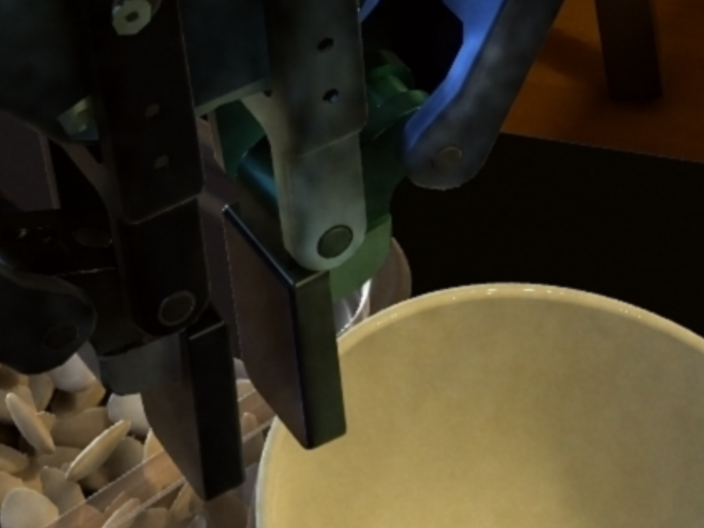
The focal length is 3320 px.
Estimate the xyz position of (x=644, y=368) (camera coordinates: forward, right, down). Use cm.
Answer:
(60.3, 5.3, 1.9)

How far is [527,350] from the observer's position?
602 millimetres

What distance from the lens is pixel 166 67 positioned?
1.394 feet

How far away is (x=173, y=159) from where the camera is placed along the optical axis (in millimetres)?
435

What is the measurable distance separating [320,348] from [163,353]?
0.03 m

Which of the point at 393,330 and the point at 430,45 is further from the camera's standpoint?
the point at 393,330

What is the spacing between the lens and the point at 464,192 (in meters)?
0.76

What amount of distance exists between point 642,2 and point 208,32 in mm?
1630

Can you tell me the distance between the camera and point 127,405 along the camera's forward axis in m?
0.63

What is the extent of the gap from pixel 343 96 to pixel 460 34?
0.112ft

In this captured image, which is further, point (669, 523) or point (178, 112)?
point (669, 523)

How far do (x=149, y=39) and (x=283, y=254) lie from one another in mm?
61

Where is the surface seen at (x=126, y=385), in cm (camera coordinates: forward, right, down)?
(47.0, -3.2, 1.7)

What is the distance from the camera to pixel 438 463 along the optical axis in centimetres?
61.2

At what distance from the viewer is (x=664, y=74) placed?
209.3cm

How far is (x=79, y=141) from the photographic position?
17.13 inches

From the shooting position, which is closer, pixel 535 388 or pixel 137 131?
pixel 137 131

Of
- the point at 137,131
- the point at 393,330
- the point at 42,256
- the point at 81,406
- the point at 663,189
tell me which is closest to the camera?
the point at 137,131

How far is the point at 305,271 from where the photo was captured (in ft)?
1.55

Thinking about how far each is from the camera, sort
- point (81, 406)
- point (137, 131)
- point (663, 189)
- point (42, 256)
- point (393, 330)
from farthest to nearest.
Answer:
point (663, 189), point (81, 406), point (393, 330), point (42, 256), point (137, 131)

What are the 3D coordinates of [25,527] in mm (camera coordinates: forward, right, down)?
(603, -59, 48)

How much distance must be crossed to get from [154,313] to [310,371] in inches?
1.39

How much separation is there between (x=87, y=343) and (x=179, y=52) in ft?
0.19
